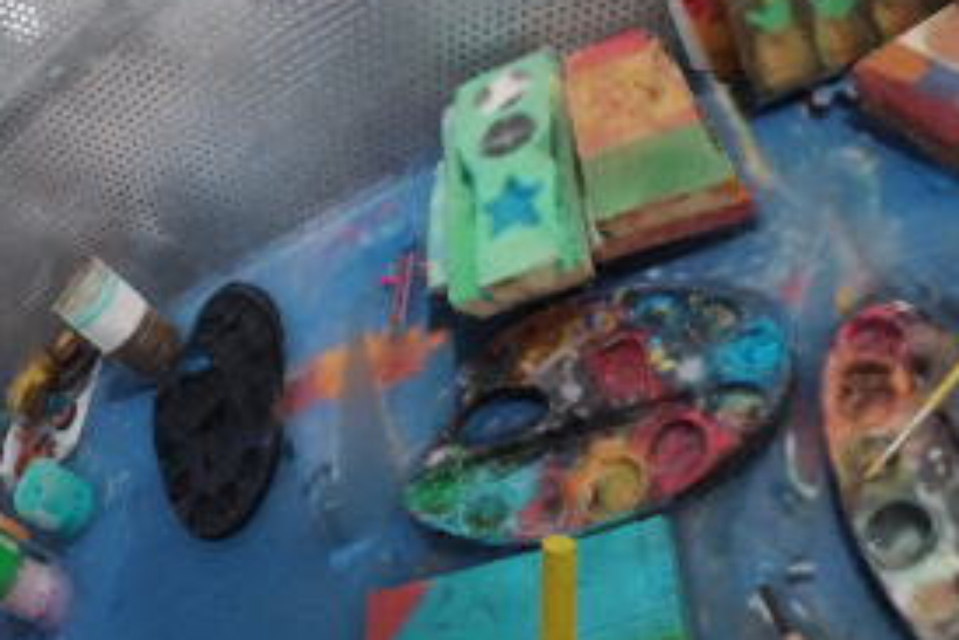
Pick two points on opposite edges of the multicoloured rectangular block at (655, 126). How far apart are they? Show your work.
Actual size: about 8.0 cm
Edge pixels: (577, 152), (699, 112)
Size in the image = sqrt((699 - 577)^2 + (152 - 112)^2) = 128 px
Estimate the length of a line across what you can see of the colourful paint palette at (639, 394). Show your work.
Actual size: about 21.7 cm
Edge pixels: (406, 488), (783, 337)
Size in the image = sqrt((783 - 406)^2 + (488 - 337)^2) = 406 px
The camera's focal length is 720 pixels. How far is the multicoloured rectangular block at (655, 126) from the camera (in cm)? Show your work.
Distance from the camera = focal length * actual size / size in the image = 720 * 8.0 / 128 = 45.0 cm
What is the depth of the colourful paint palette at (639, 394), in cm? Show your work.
Distance from the camera = focal length * actual size / size in the image = 720 * 21.7 / 406 = 38.5 cm
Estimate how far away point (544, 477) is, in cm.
36.0
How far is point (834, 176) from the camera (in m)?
0.397
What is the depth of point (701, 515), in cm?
32.4
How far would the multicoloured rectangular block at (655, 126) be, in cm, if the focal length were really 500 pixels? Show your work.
Distance from the camera = focal length * actual size / size in the image = 500 * 8.0 / 128 = 31.2 cm
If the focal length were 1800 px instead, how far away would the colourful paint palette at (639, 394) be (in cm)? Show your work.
Distance from the camera = focal length * actual size / size in the image = 1800 * 21.7 / 406 = 96.2 cm
